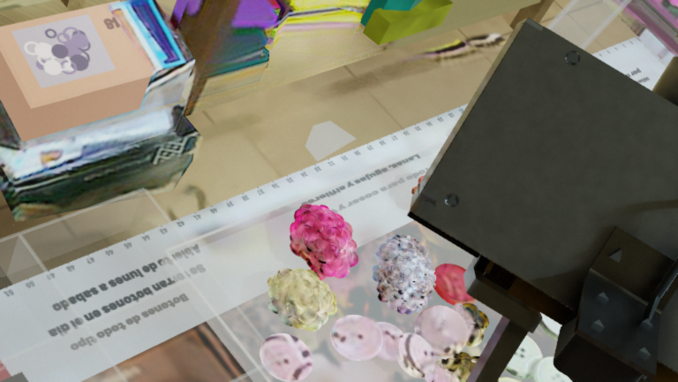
Question: How far off is the spot at pixel (661,246) from the loose button at (447,332)? I need it in cm. Tell me briefly.
Answer: Straight line: 17.9cm.

Question: How far off is the spot at pixel (347,324) from the spot at pixel (506,141)? I need it in cm. Tell me briefly.
Answer: Straight line: 17.2cm.

Question: How far off is the spot at pixel (533,63) from the spot at pixel (362,349)? I need it in cm. Tell me briefly.
Answer: Straight line: 18.8cm.

Question: How far off is the spot at pixel (600,248) from the spot at pixel (441,198)? I need it in cm. Tell me briefly.
Answer: Straight line: 5.4cm.

